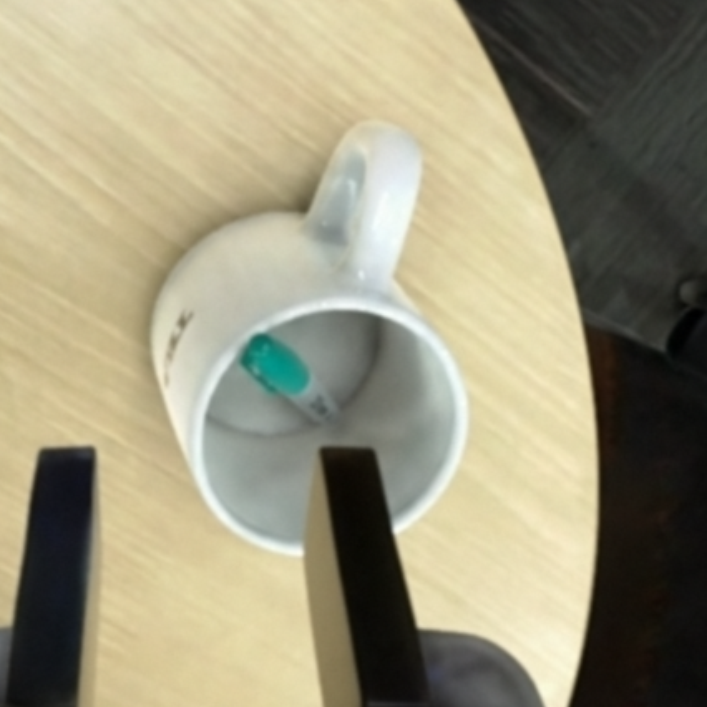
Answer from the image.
- What distance is point (195, 643) from the camera at, in millimetres?
- ~451 mm.
- i need the depth for point (560, 570)
Measure in millimetres.
- ~484 mm.
- How far is point (465, 238) from me, looking through this camera, in millimetres?
- ~419 mm.
- depth from camera for point (120, 181)
Measure in millimetres.
- ~376 mm.
- Give the depth of point (379, 432) relative to the camera. Measure in millimetres.
- ~387 mm.
